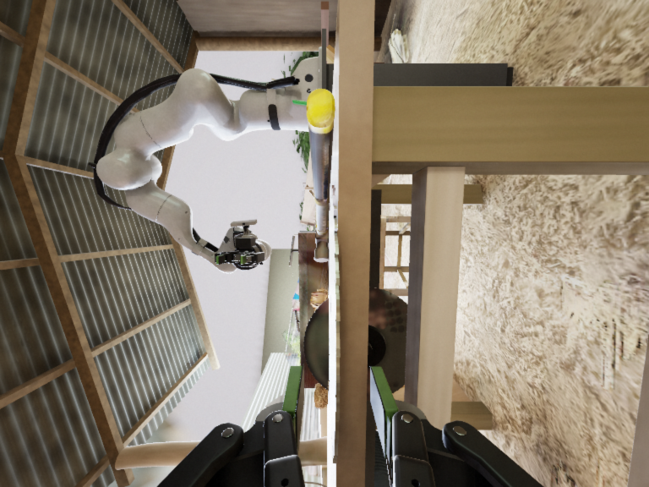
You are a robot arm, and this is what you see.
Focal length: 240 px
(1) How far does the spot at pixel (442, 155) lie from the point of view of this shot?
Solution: 0.236 m
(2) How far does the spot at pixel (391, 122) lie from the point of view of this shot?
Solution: 0.233 m
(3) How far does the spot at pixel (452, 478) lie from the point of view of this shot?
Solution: 0.091 m
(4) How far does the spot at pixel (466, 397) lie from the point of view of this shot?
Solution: 1.141 m
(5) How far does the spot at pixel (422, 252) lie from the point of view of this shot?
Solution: 0.262 m
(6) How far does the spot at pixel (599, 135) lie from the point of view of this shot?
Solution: 0.234 m
